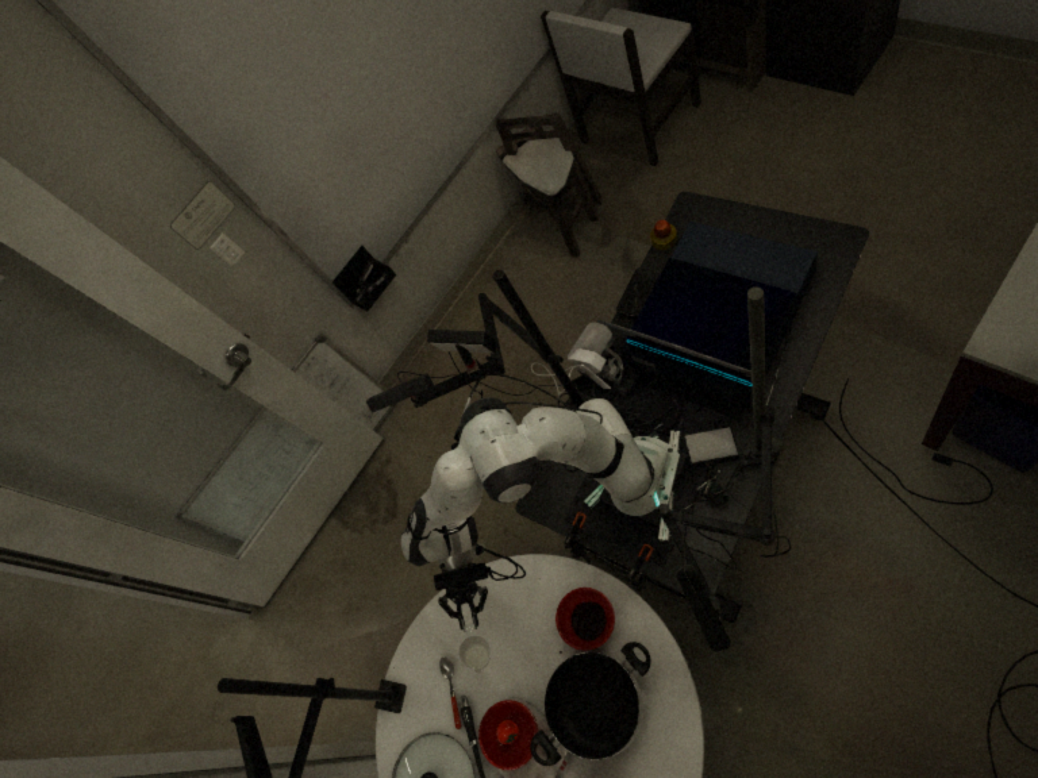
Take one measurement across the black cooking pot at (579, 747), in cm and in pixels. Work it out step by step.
Real span ~ 25.3 cm
Opposite edges: (544, 697), (643, 711)
Apparent span = sqrt((643 - 544)**2 + (711 - 697)**2) = 100 px
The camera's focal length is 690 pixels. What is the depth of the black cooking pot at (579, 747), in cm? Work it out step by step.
Distance = focal length * real span / apparent span = 690 * 25.3 / 100 = 174.6 cm
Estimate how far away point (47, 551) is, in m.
2.145
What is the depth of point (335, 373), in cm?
298.1
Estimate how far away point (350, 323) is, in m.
2.962
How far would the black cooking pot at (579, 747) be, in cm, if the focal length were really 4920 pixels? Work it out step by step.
Distance = focal length * real span / apparent span = 4920 * 25.3 / 100 = 1244.8 cm
